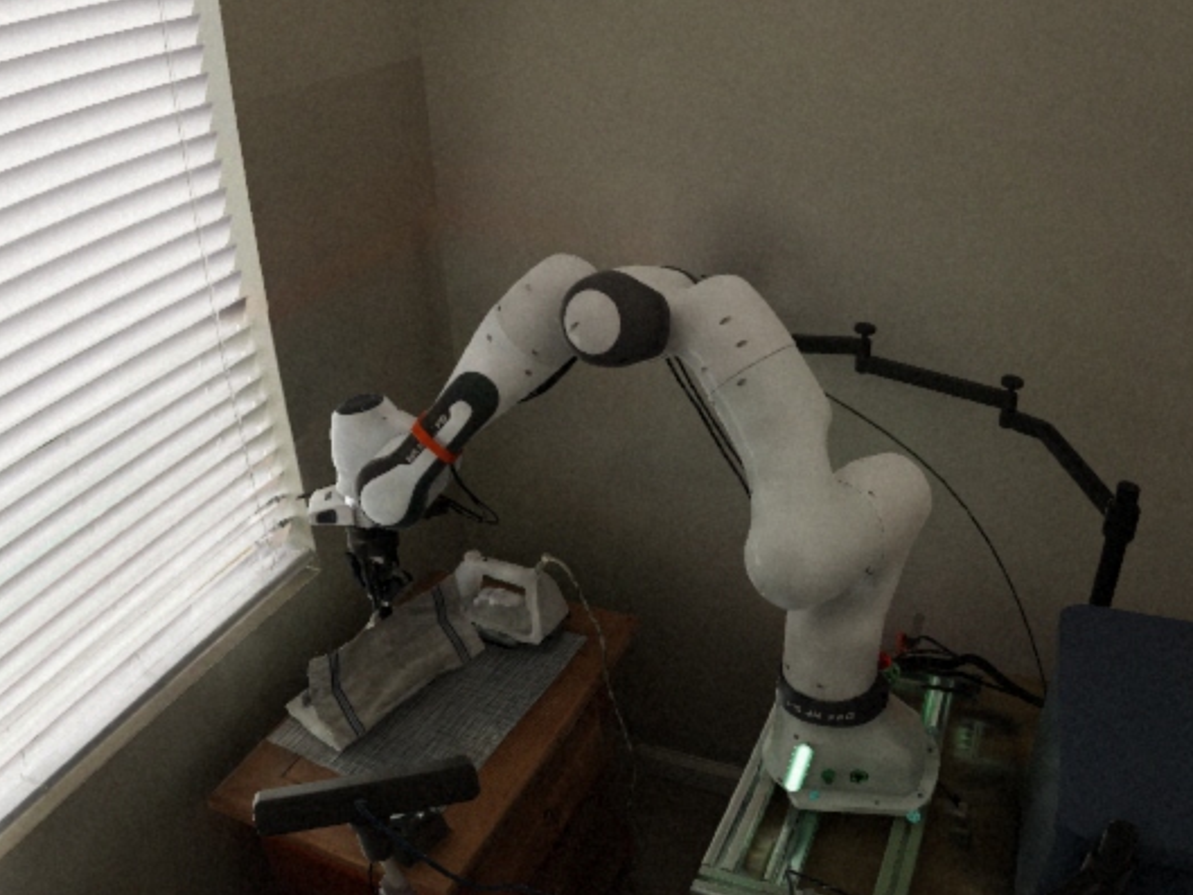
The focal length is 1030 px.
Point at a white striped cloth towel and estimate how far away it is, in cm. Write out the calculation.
Location: (389, 679)
Edge pixels: (300, 721), (459, 609)
Apparent span = √((459 − 300)² + (721 − 609)²) = 194 px
True span ≈ 32.1 cm
Distance from the camera = focal length × true span ÷ apparent span = 1030 × 32.1 ÷ 194 = 170.4 cm
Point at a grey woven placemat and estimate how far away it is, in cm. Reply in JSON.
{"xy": [447, 713], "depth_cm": 156.7}
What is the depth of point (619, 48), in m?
1.520
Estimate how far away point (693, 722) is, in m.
2.187
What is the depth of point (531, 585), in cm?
164.5
